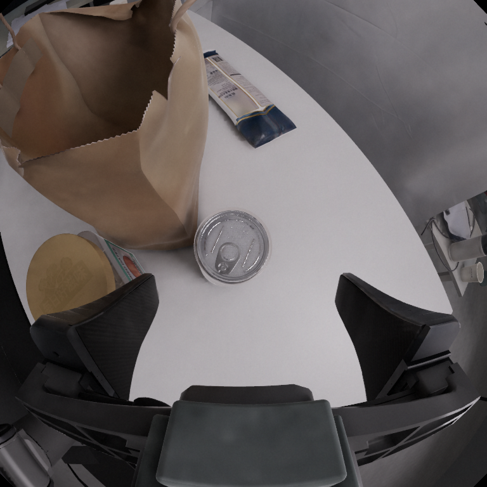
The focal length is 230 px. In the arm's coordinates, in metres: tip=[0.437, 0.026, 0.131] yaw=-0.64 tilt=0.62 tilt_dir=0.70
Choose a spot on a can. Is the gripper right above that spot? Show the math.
Can: at (238, 253)
Spot straight below the gripper: (224, 290)
Gap right in the image: about 0.005 m
Gap up in the image: about 0.032 m
Image right, in the arm's axes = (cos(yaw), sin(yaw)) = (cos(-0.64), sin(-0.64)) = (0.802, -0.597)
Image up, in the arm's axes = (-sin(yaw), cos(yaw)) = (0.597, 0.802)
Move = gap right * image right + gap up * image up = 0.005 * (0.802, -0.597) + 0.032 * (0.597, 0.802) = (0.023, 0.023) m
Goal = tip + move = (0.437, 0.026) + (0.023, 0.023) = (0.460, 0.049) m
Distance to move = sqrt(0.023^2 + 0.023^2) = 0.033 m
Lined up (within 0.02 m)? 0.033 >= 0.02, so no
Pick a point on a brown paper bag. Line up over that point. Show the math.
Brown paper bag: at (144, 90)
Spot straight below the gripper: (224, 290)
Gap right in the image: about -0.131 m
Gap up in the image: about 0.266 m
Image right, in the arm's axes = (cos(yaw), sin(yaw)) = (cos(-0.64), sin(-0.64)) = (0.802, -0.597)
Image up, in the arm's axes = (-sin(yaw), cos(yaw)) = (0.597, 0.802)
Move = gap right * image right + gap up * image up = -0.131 * (0.802, -0.597) + 0.266 * (0.597, 0.802) = (0.054, 0.292) m
Goal = tip + move = (0.437, 0.026) + (0.054, 0.292) = (0.491, 0.318) m
Distance to move = sqrt(0.054^2 + 0.292^2) = 0.297 m
Lined up already (within 0.02 m)? 0.297 >= 0.02, so no
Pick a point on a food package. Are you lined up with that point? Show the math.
Food package: at (229, 82)
Spot straight below the gripper: (224, 290)
Gap right in the image: about -0.004 m
Gap up in the image: about 0.375 m
Image right, in the arm's axes = (cos(yaw), sin(yaw)) = (cos(-0.64), sin(-0.64)) = (0.802, -0.597)
Image up, in the arm's axes = (-sin(yaw), cos(yaw)) = (0.597, 0.802)
Move = gap right * image right + gap up * image up = -0.004 * (0.802, -0.597) + 0.375 * (0.597, 0.802) = (0.221, 0.303) m
Goal = tip + move = (0.437, 0.026) + (0.221, 0.303) = (0.658, 0.329) m
Distance to move = sqrt(0.221^2 + 0.303^2) = 0.375 m
Lined up (within 0.02 m)? 0.375 >= 0.02, so no
